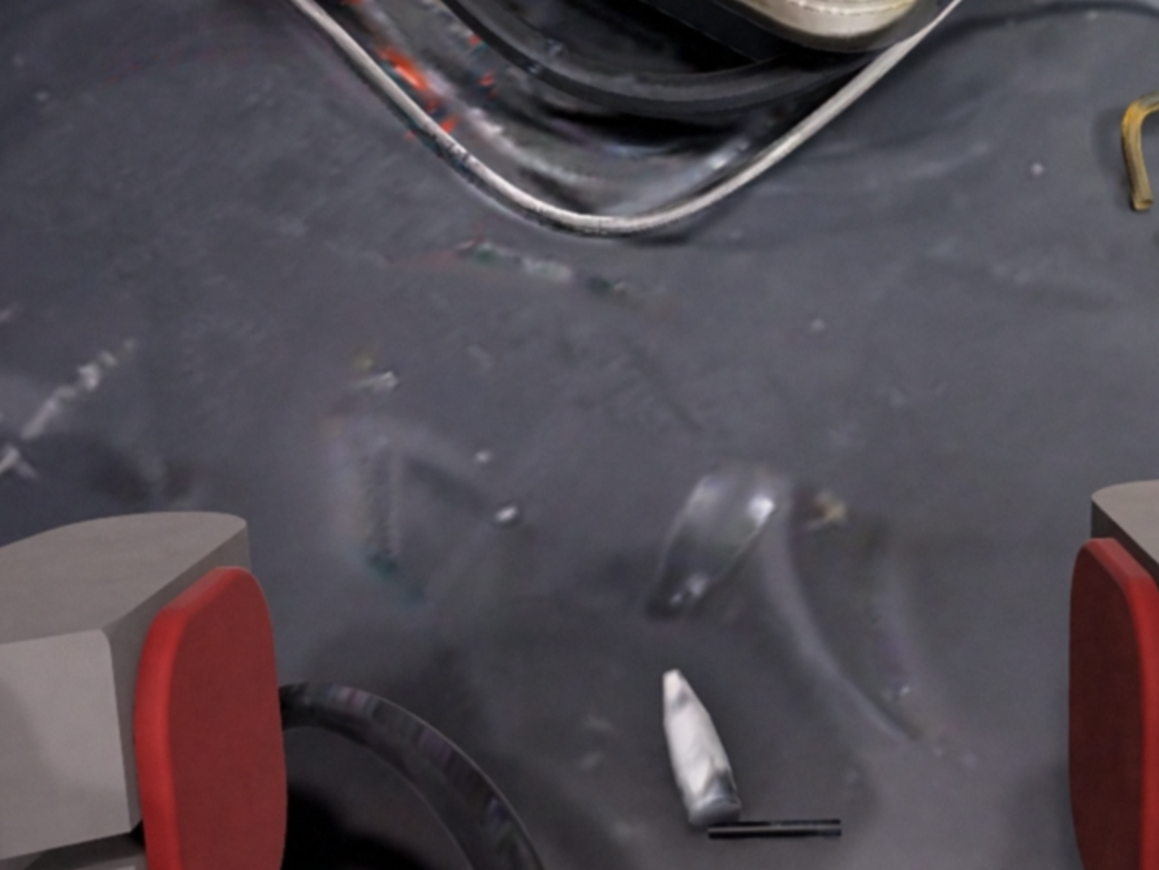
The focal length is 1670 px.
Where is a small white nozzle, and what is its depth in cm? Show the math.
Pixel: (705, 766)
Edge pixels: (670, 671), (717, 823)
Apparent size = √((717 − 670)² + (823 − 671)²) = 159 px
True size ≈ 2.1 cm
Depth = focal length × true size / apparent size = 1670 × 2.1 / 159 = 22.1 cm
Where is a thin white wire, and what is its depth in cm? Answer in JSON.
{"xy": [549, 215], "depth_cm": 26.2}
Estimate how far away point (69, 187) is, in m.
0.271
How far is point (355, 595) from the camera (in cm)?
23.1
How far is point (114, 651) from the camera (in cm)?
12.2
